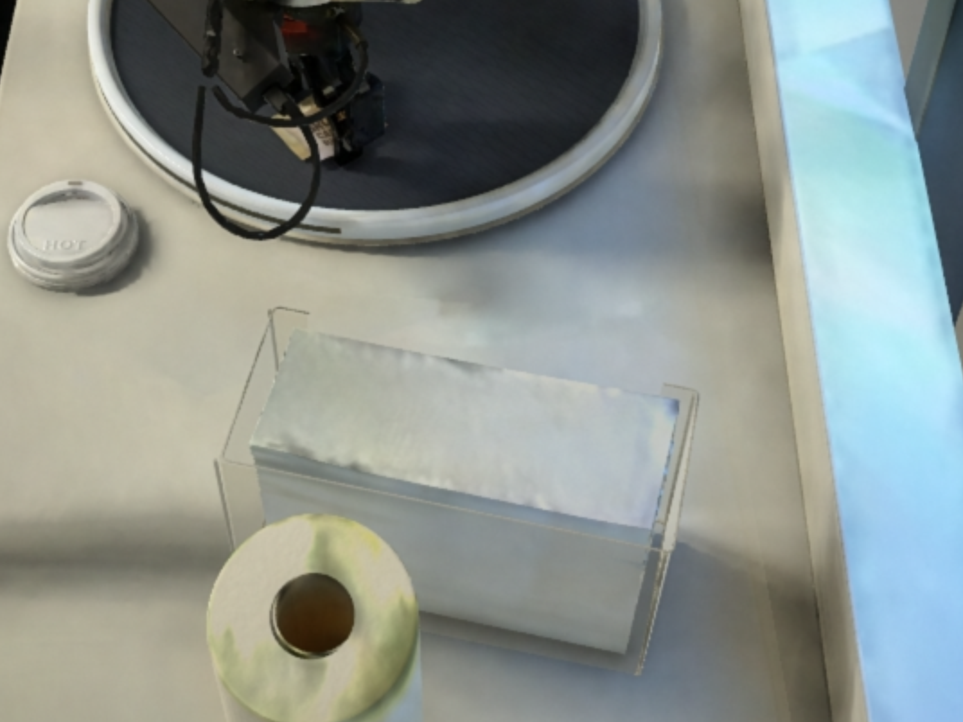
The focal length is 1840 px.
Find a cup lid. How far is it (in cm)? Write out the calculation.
Position in the image: (87, 223)
Endpoints: (8, 232), (136, 232)
Size in pixels = 136 − 8 = 128 px
Physical size ≈ 9.1 cm
Distance from the camera = focal length × physical size / size in pixels = 1840 × 9.1 / 128 = 130.8 cm
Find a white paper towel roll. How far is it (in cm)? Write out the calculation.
Position in the image: (306, 642)
Endpoints: (210, 651), (420, 643)
Size in pixels = √((420 − 210)² + (651 − 643)²) = 210 px
Physical size ≈ 9.7 cm
Distance from the camera = focal length × physical size / size in pixels = 1840 × 9.7 / 210 = 85.0 cm
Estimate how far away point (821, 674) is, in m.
1.151
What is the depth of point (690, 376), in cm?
128.6
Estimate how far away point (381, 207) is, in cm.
134.5
